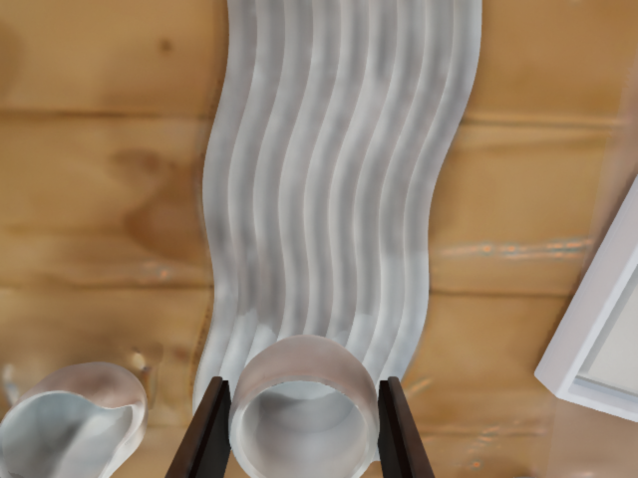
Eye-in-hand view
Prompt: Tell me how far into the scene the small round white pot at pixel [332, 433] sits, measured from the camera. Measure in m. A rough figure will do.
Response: Around 0.14 metres.

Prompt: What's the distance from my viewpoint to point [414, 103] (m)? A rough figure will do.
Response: Looks like 0.15 metres.

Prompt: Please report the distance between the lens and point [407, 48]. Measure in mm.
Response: Close to 150 millimetres.

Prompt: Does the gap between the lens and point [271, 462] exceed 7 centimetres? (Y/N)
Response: Y

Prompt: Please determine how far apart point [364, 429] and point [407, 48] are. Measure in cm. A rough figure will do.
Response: Estimated: 17 centimetres.

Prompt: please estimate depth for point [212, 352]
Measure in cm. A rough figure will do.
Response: Point [212, 352] sits about 18 centimetres away.

